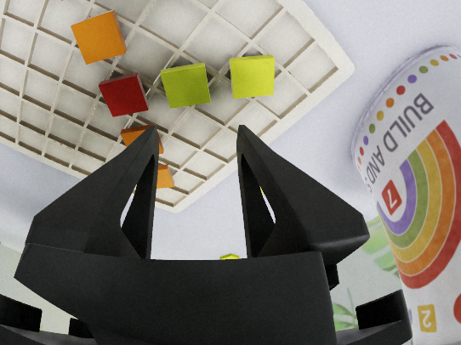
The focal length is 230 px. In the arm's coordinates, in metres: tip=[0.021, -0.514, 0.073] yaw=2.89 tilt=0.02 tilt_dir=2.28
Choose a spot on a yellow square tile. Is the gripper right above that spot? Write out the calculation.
Yellow square tile: at (261, 75)
Going straight down, the gripper lands at: (196, 98)
Error right in the picture ≈ 0.038 m
Error up in the picture ≈ 0.017 m
Picture right, in the arm's axes = (cos(yaw), sin(yaw)) = (cos(2.89), sin(2.89)) = (-0.969, 0.249)
Picture up, in the arm's axes = (-sin(yaw), cos(yaw)) = (-0.249, -0.969)
Move = error right · picture right + error up · picture up = 0.038 · (-0.969, 0.249) + 0.017 · (-0.249, -0.969) = (-0.041, -0.007) m
New position = tip + move = (0.021, -0.514) + (-0.041, -0.007) = (-0.020, -0.521) m
Distance to move = √((-0.041)² + (-0.007)²) = 0.042 m
Lined up (within 0.02 m)? 0.042 ≥ 0.02, so no
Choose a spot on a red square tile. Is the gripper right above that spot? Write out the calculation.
Red square tile: at (126, 101)
Going straight down, the gripper lands at: (196, 98)
Error right in the picture ≈ -0.043 m
Error up in the picture ≈ 0.000 m
Picture right, in the arm's axes = (cos(yaw), sin(yaw)) = (cos(2.89), sin(2.89)) = (-0.969, 0.249)
Picture up, in the arm's axes = (-sin(yaw), cos(yaw)) = (-0.249, -0.969)
Move = error right · picture right + error up · picture up = -0.043 · (-0.969, 0.249) + 0.000 · (-0.249, -0.969) = (0.042, -0.011) m
New position = tip + move = (0.021, -0.514) + (0.042, -0.011) = (0.063, -0.525) m
Distance to move = √(0.042² + (-0.011)²) = 0.043 m
Lined up (within 0.02 m)? 0.043 ≥ 0.02, so no
